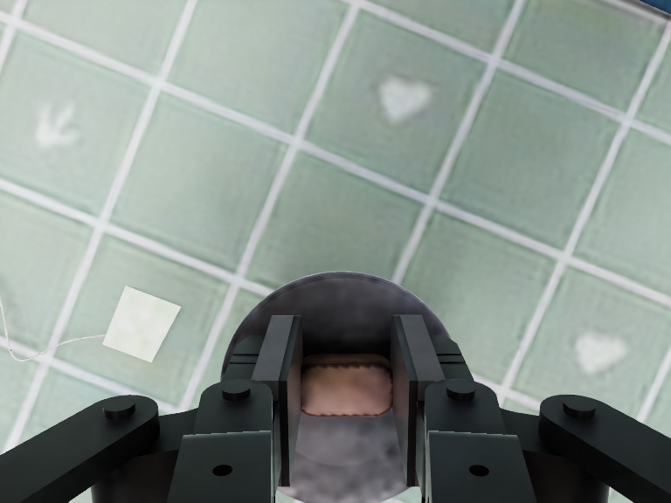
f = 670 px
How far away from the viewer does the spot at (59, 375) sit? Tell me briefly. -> The camera is 8.8 in from the spot at (59, 375).
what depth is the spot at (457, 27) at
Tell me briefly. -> I'd estimate 8.6 in.
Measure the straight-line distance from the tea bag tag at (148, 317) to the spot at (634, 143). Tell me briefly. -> The distance is about 6.8 in.
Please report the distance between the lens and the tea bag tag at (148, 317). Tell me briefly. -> Close to 8.7 in.
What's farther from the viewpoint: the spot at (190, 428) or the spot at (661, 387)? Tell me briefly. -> The spot at (661, 387) is the farther one.
